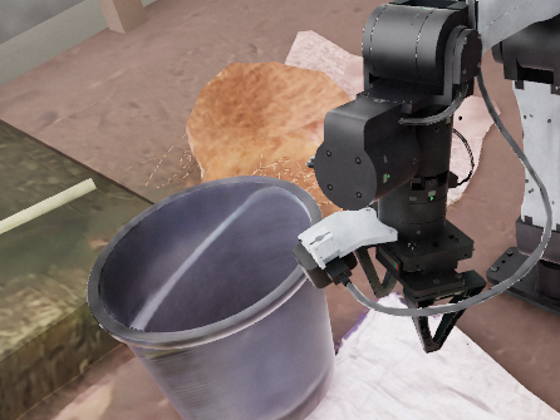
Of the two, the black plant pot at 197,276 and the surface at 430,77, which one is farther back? black plant pot at 197,276
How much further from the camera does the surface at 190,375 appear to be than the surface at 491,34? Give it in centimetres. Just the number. 21.9
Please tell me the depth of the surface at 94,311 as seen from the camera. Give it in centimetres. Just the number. 85.6
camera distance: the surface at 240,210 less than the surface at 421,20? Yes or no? No.
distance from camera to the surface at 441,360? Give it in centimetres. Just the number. 98.6
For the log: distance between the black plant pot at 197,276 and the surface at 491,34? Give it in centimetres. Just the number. 56.0
